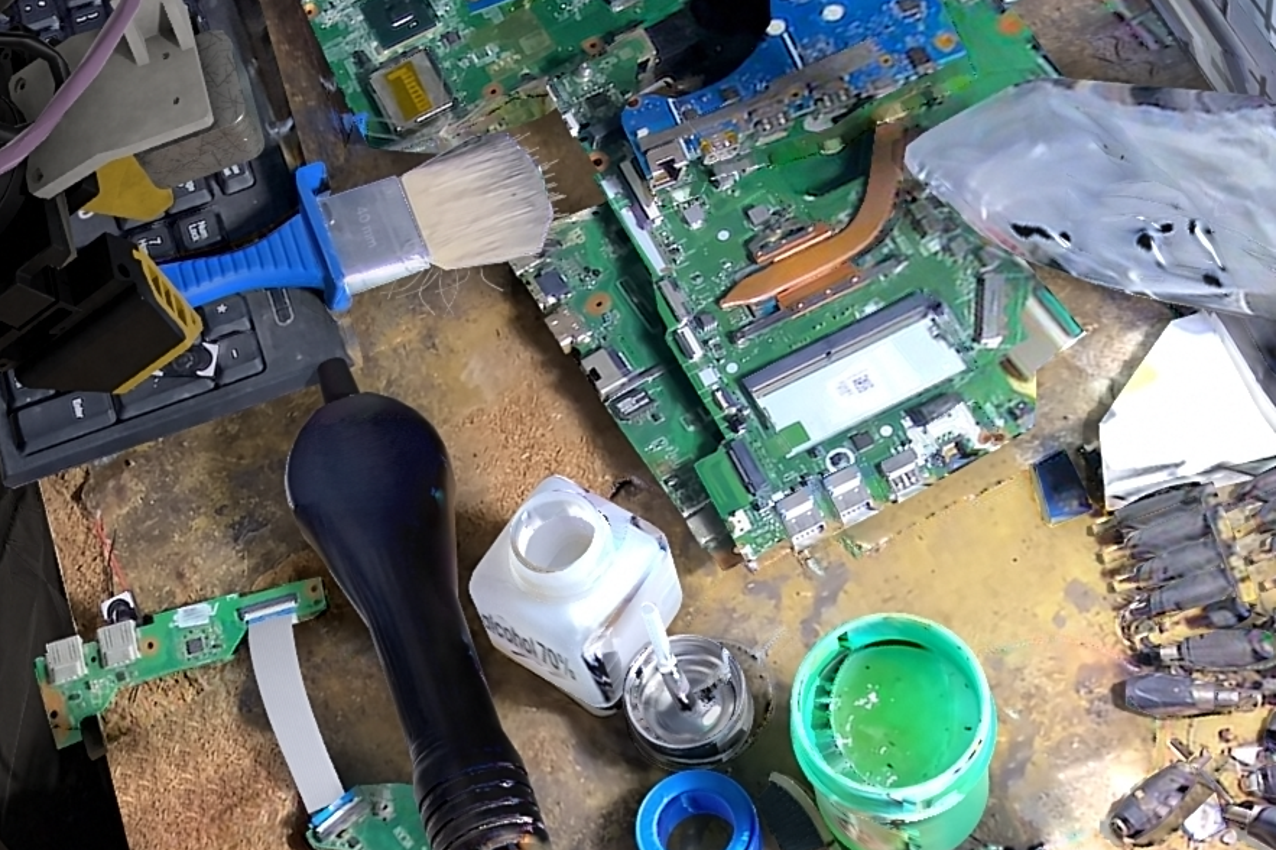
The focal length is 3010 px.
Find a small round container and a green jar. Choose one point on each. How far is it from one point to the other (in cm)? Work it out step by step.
Small round container: at (687, 684), depth ≈ 100.1 cm
Green jar: at (896, 788), depth ≈ 92.9 cm
Difference across the image ≈ 6.4 cm
Depth difference = 100.1 - 92.9 = 7.2 cm
Total distance = √(difference across the image² + depth difference²) = √(6.4² + 7.2²) = 9.6 cm
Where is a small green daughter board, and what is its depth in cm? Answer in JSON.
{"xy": [71, 665], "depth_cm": 106.3}
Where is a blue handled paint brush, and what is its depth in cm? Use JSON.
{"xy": [494, 213], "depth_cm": 112.3}
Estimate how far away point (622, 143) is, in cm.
113.6
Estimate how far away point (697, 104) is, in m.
1.111
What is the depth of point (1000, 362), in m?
1.038
